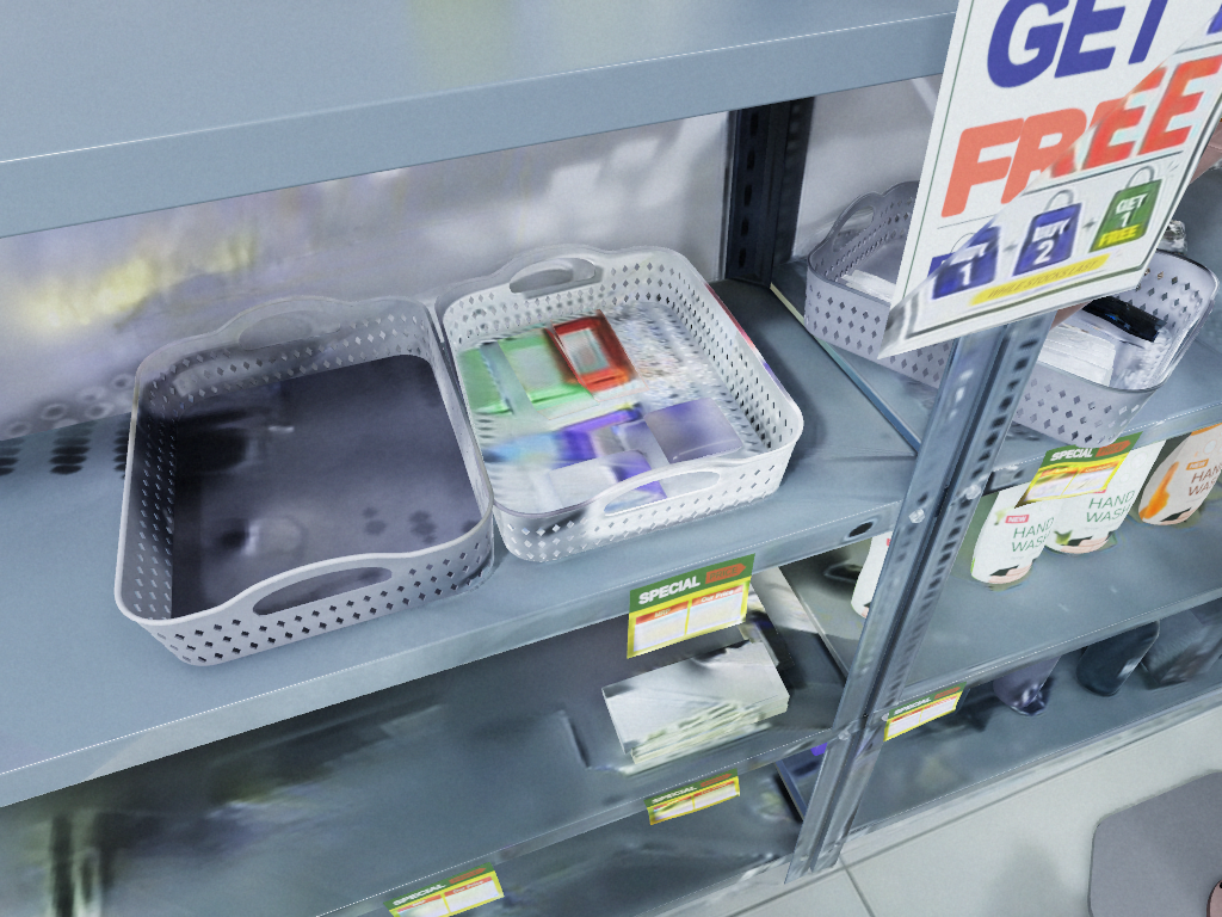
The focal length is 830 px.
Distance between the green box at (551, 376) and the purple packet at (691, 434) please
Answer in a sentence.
Taking depth into account, the green box at (551, 376) and the purple packet at (691, 434) are 16.2 centimetres apart.
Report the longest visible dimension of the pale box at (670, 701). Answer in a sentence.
The true length of the pale box at (670, 701), not its pixel size, is 18.9 centimetres.
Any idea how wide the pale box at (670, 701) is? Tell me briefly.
Edge to edge, the pale box at (670, 701) spans 7.8 centimetres.
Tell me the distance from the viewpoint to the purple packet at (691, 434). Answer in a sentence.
Relative to the camera, the purple packet at (691, 434) sits at a depth of 72.8 centimetres.
